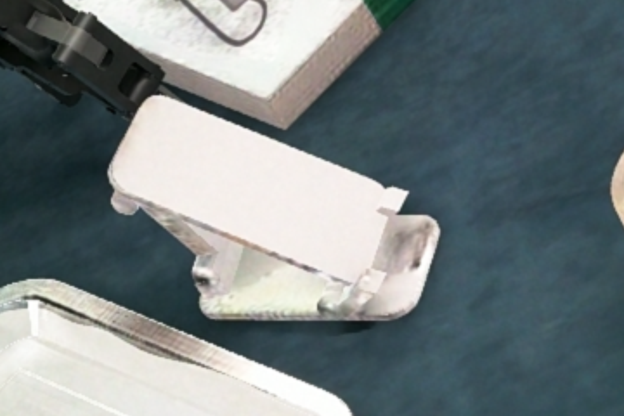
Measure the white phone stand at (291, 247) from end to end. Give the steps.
Actual size: about 14.3 cm
Opposite edges: (109, 175), (419, 298)
Apparent size = sqrt((419 - 109)^2 + (298 - 175)^2) = 334 px
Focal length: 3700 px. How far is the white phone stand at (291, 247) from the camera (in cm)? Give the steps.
Distance = focal length * actual size / apparent size = 3700 * 14.3 / 334 = 158.4 cm
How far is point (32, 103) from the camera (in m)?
1.787
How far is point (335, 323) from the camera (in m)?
1.577
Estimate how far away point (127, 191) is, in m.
1.525
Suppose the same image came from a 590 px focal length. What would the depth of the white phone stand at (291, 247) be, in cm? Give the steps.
Distance = focal length * actual size / apparent size = 590 * 14.3 / 334 = 25.3 cm
